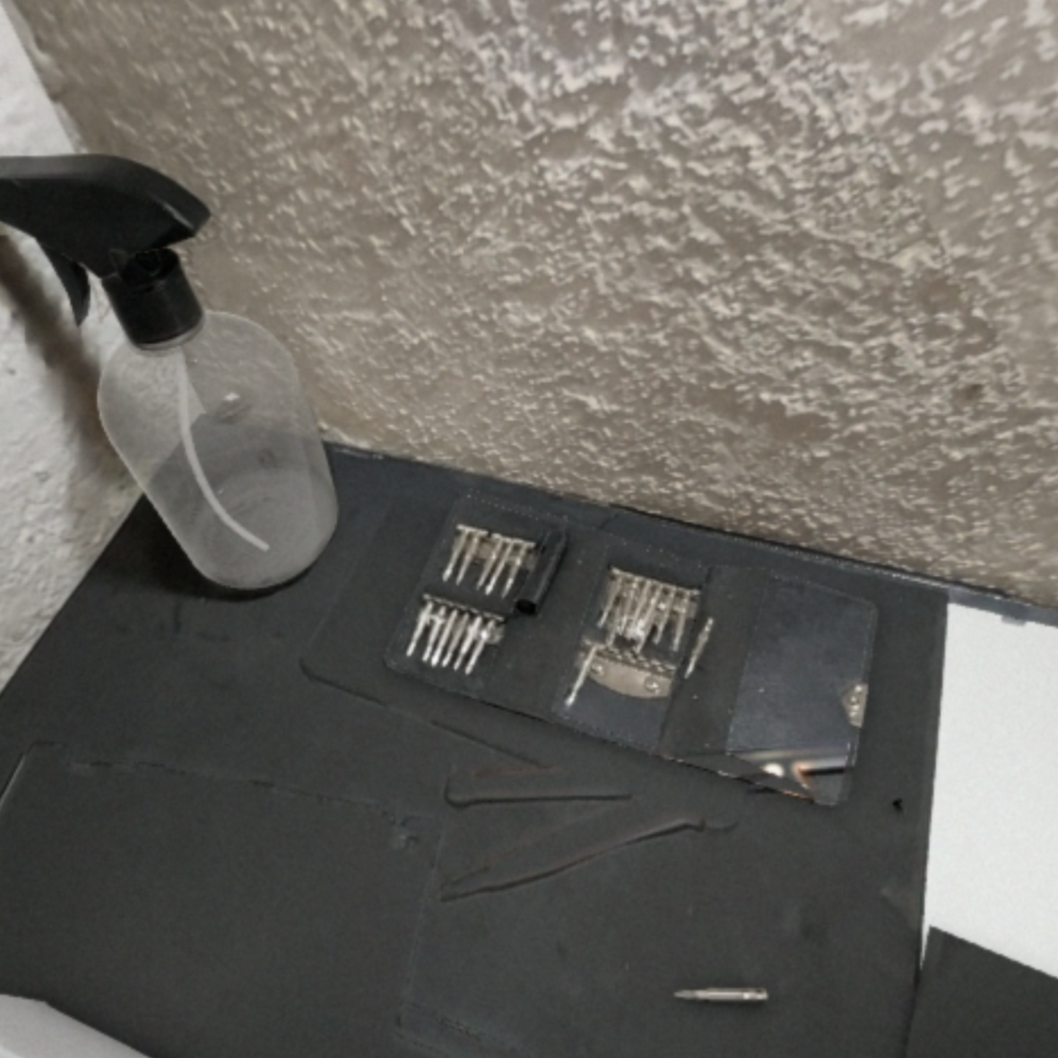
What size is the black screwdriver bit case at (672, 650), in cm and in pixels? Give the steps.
Actual size ≈ 20.2 cm
Endpoints: (420, 576), (864, 707)
Size in the image = √((864 - 420)² + (707 - 576)²) = 463 px
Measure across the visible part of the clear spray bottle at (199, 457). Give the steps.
Actual size ≈ 7.9 cm
Endpoints: (135, 479), (313, 420)
Size in the image = √((313 - 135)² + (479 - 420)²) = 188 px
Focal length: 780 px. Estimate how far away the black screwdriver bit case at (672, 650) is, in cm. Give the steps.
Depth = focal length · actual size / size in the image = 780 · 20.2 / 463 = 34.0 cm
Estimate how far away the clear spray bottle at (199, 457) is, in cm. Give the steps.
Depth = focal length · actual size / size in the image = 780 · 7.9 / 188 = 32.8 cm
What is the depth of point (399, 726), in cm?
34.2
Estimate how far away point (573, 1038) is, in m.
0.273
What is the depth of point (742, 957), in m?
0.281
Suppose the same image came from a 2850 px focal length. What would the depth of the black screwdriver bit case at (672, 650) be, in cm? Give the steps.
Depth = focal length · actual size / size in the image = 2850 · 20.2 / 463 = 124.3 cm
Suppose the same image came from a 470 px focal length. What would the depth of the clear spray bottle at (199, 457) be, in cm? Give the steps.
Depth = focal length · actual size / size in the image = 470 · 7.9 / 188 = 19.8 cm
